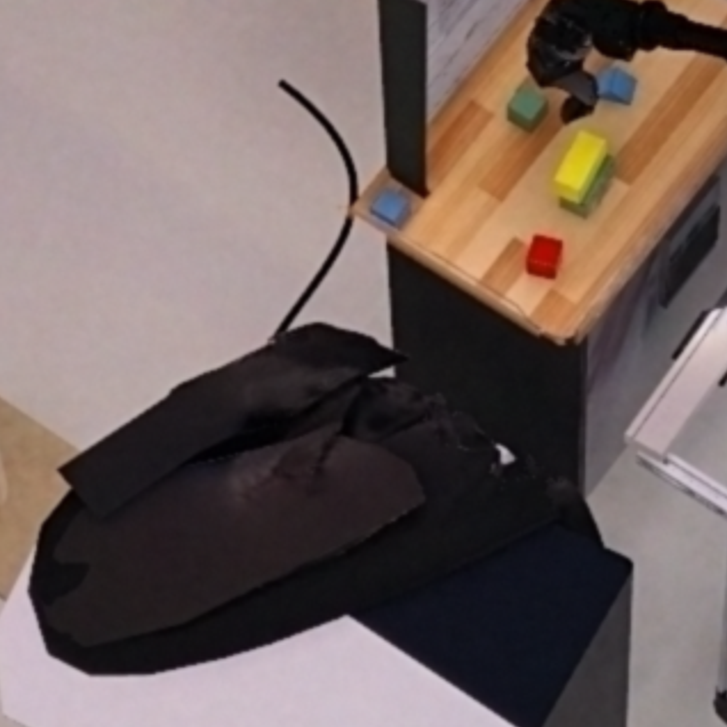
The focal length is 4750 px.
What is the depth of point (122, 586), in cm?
443.5
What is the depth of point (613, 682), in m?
4.586
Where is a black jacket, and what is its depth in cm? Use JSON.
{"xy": [286, 462], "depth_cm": 444.0}
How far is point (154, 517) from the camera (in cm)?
445.2
